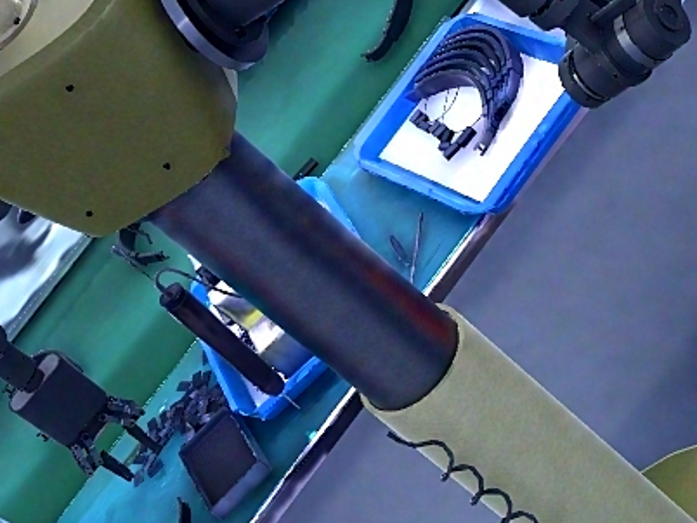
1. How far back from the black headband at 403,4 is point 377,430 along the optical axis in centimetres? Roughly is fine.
80 cm
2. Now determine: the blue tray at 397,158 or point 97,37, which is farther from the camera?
the blue tray at 397,158
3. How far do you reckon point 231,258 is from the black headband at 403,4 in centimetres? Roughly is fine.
106 cm
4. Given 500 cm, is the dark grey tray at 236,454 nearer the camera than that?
yep
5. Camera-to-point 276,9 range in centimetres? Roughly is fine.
369 cm
